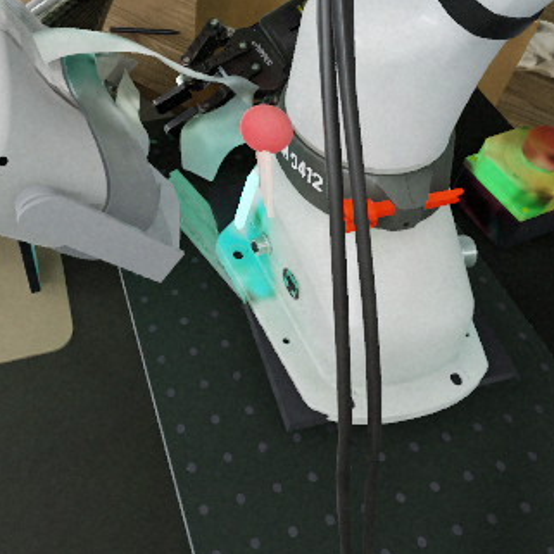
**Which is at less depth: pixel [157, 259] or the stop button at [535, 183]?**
Weighing pixel [157, 259] against the stop button at [535, 183] for camera distance, the nearer is pixel [157, 259].

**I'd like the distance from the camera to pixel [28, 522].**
The camera depth at pixel [28, 522] is 17.4 inches.

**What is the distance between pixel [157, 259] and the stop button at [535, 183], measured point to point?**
The Euclidean distance from pixel [157, 259] to the stop button at [535, 183] measures 13.4 inches.

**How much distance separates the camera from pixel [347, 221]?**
The distance from the camera to pixel [347, 221] is 15.6 inches.

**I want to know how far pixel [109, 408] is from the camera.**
In this image, the depth of pixel [109, 408] is roughly 19.2 inches.

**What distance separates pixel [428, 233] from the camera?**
The distance from the camera to pixel [428, 233] is 17.4 inches.

